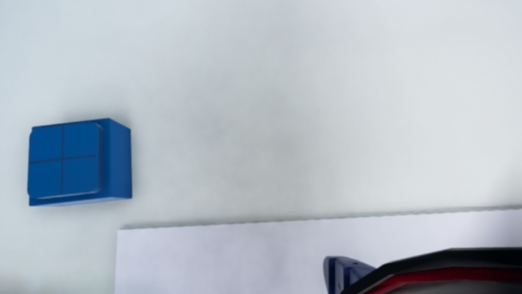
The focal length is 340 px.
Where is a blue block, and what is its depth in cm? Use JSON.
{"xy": [76, 169], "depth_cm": 12.5}
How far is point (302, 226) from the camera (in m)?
0.139
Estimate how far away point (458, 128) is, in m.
0.148
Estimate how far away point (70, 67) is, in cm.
16.0
